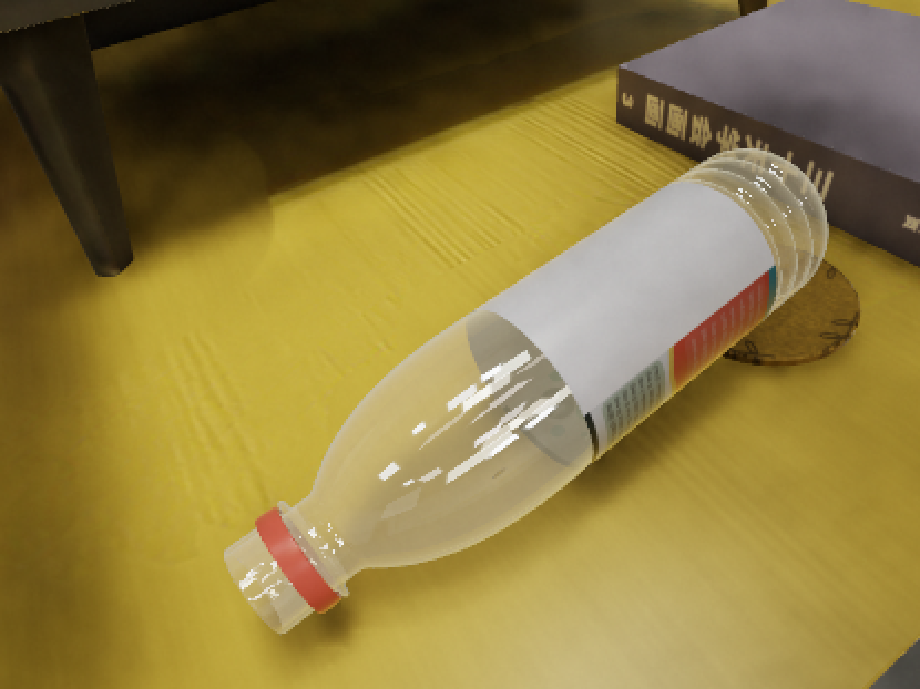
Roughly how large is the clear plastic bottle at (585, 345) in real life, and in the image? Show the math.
Real size ≈ 21.5 cm
Opposite edges: (247, 600), (808, 179)
Apparent size = sqrt((808 - 247)^2 + (600 - 179)^2) = 701 px
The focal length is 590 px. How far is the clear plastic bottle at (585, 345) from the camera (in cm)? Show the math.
Depth = focal length * real size / apparent size = 590 * 21.5 / 701 = 18.1 cm
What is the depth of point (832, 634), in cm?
16.2
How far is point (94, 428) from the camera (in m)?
0.241
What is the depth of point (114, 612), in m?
0.186
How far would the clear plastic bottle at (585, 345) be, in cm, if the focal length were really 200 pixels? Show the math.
Depth = focal length * real size / apparent size = 200 * 21.5 / 701 = 6.1 cm
